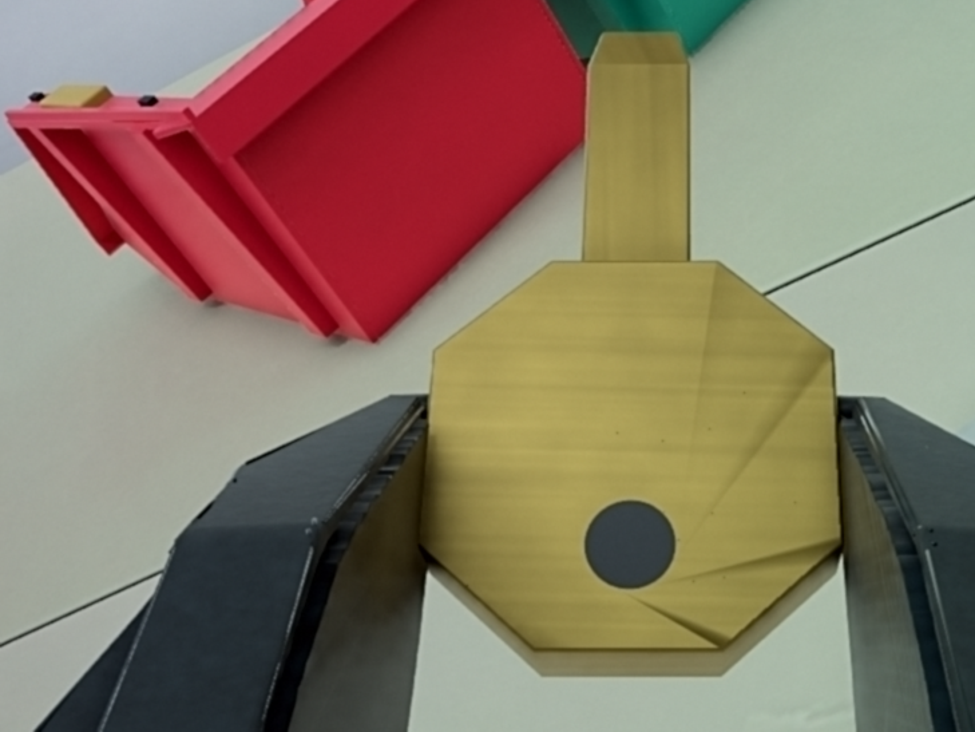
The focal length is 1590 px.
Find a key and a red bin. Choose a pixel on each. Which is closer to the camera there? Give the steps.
Key: at (685, 511), depth ≈ 10.5 cm
Red bin: at (280, 202), depth ≈ 37.9 cm
Compare the depths: 10.5 < 37.9
Closer to the camera: key
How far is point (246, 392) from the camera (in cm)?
41.6
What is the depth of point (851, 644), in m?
0.103
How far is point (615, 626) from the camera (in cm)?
10.1
